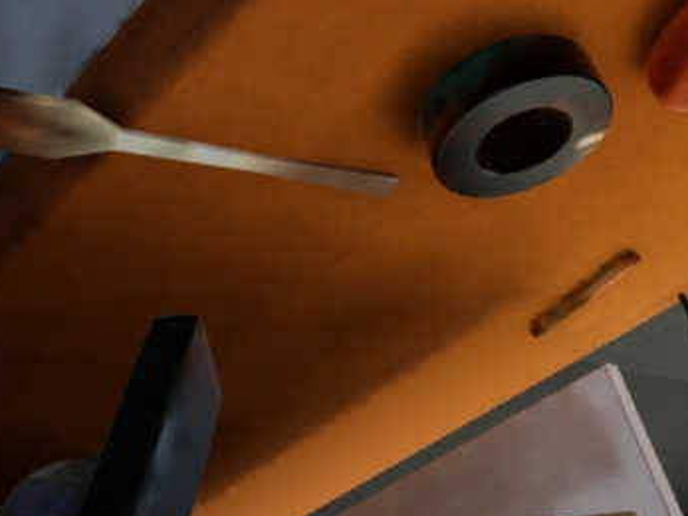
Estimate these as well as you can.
If you stretched a string from the spoon at x=68, y=128 straight to the thin brown rod at x=611, y=274, how long would it be? No need to be exact.
0.29 m
Estimate how far from the lens the thin brown rod at x=611, y=274 is. No need to be exact.
0.42 m
Who's farther from the camera here, the spot at x=643, y=467 or the spoon at x=68, y=128?
the spot at x=643, y=467
From the camera's viewpoint, is the spot at x=429, y=397 closer in than the spot at x=371, y=0? Write 1 for yes and 0 for no.
0
Estimate the distance between the camera and the spot at x=585, y=473. No need to be exact.
0.42 m
